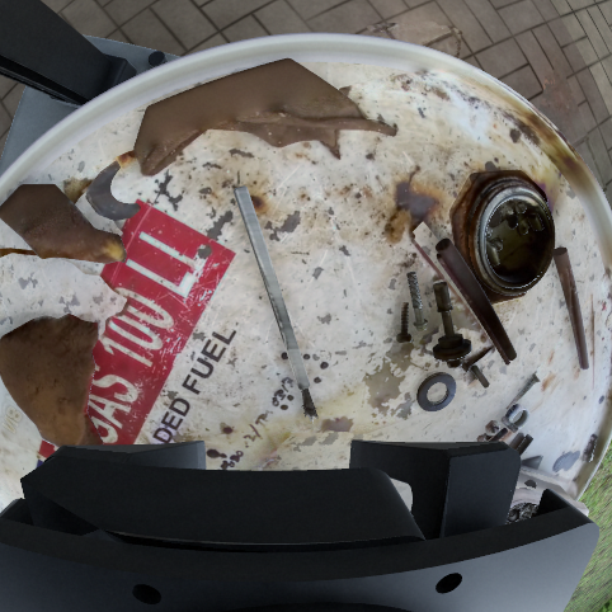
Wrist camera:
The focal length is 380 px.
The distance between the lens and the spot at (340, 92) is 18 cm.
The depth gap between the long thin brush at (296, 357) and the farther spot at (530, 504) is 4 cm.
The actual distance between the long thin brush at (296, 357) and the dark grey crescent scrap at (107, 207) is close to 14 cm.
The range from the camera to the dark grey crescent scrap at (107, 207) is 18 cm.
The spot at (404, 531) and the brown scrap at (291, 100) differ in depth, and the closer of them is the spot at (404, 531).
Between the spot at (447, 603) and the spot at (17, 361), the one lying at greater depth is the spot at (17, 361).
